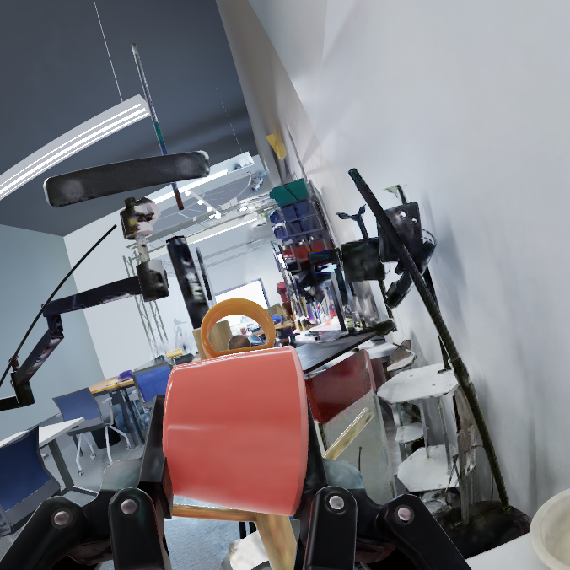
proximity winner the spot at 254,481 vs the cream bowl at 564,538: The spot at 254,481.
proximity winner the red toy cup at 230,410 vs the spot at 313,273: The red toy cup at 230,410.
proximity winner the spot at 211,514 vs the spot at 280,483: The spot at 280,483.
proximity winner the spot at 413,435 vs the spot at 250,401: The spot at 250,401.
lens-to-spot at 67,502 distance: 7.2 centimetres.
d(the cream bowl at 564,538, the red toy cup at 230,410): 46.8 centimetres.
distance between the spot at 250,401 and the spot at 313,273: 194.9 centimetres.
